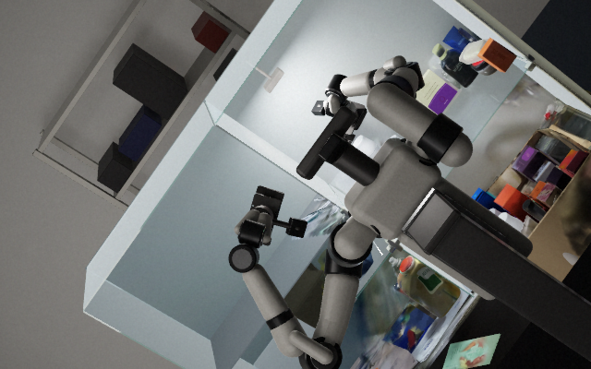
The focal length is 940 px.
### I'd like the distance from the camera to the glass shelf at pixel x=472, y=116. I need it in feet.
8.6 feet

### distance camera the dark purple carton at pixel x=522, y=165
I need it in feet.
8.2 feet

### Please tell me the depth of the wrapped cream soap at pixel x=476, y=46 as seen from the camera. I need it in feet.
8.7 feet

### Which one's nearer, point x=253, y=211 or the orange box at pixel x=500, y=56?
point x=253, y=211

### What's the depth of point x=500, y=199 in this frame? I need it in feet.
8.1 feet

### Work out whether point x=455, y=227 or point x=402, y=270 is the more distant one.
point x=402, y=270

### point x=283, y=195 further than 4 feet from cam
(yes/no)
yes

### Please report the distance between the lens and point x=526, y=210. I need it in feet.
7.7 feet

